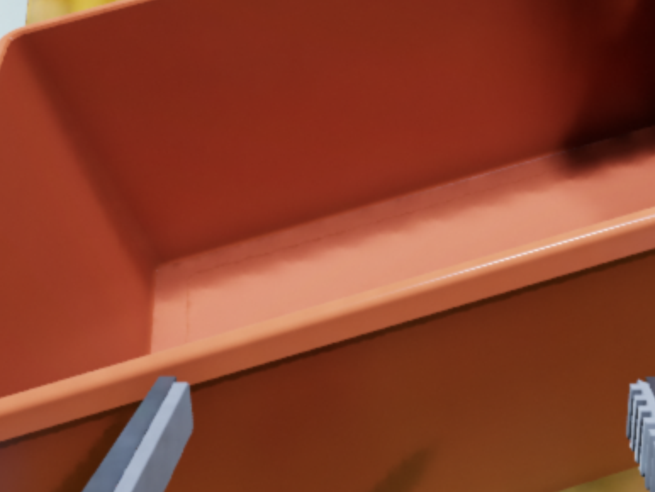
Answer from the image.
* **the spot at pixel <139, 36> distance from lens:** 38.1 centimetres
* **distance camera to the spot at pixel <391, 99>:** 40.9 centimetres
* **the spot at pixel <219, 489> depth from viewpoint:** 26.1 centimetres
